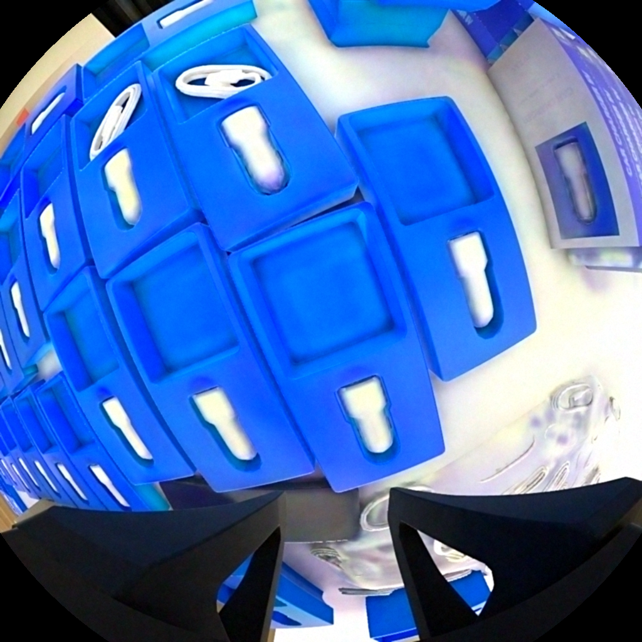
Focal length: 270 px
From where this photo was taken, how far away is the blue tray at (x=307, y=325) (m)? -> 0.153 metres or so.
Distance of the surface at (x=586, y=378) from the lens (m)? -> Roughly 0.164 metres.
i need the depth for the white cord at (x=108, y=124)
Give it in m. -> The camera is 0.116 metres from the white cord at (x=108, y=124).
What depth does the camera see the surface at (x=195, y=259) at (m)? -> It's roughly 0.146 metres from the lens.
